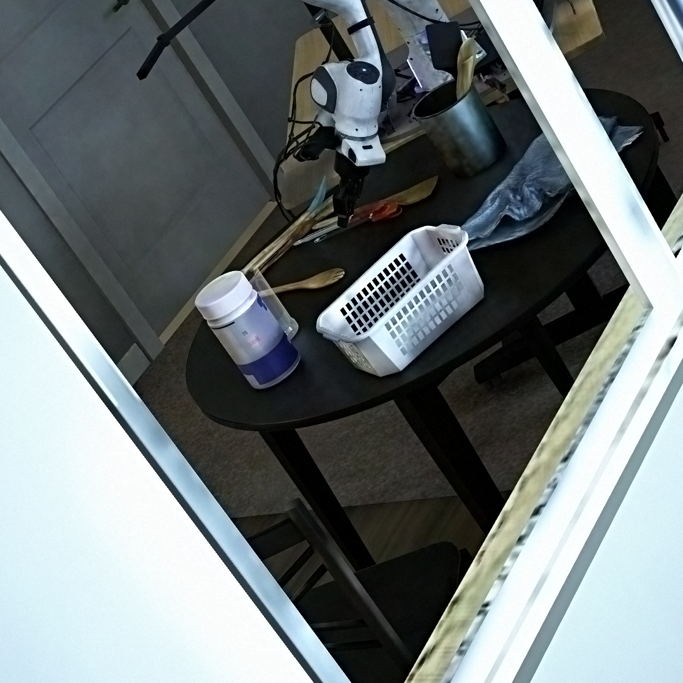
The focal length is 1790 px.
The distance from the camera to the dark grey utensil holder at [461, 134] comes out to 11.9 ft.
The distance from the camera to the white lidded plastic jar at [223, 312] comes out to 10.8 ft.
The distance from the camera to the white plastic basket at [429, 316] comes out to 10.7 ft.
The distance from the camera to pixel [254, 541] comes out to 8.9 ft.
